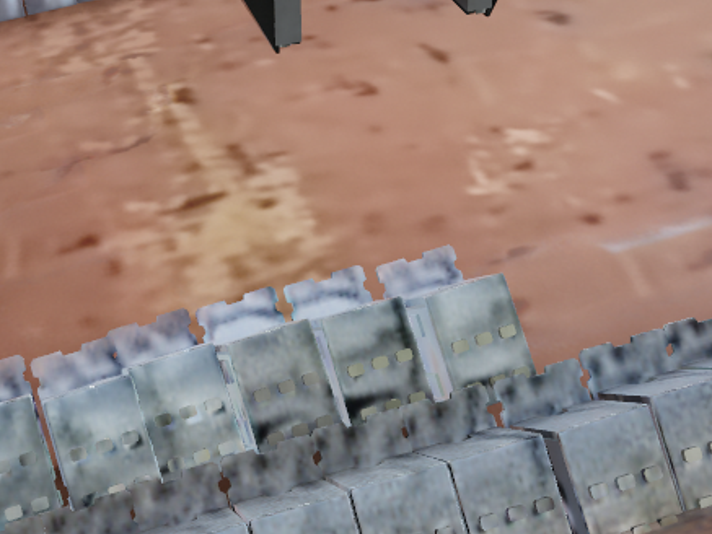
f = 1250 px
Please tell me the depth of the spot at pixel (435, 352) as seen from the camera. Report lengths in centimetres. Number only.
33.3

What's the camera depth reading for the spot at pixel (414, 163) (centimetres)? Number only.
44.0

The spot at pixel (618, 36) — depth (centimetres)? Number only.
49.5

Which is more close to camera, the spot at pixel (51, 28) or the spot at pixel (512, 153)?
spot at pixel (512, 153)

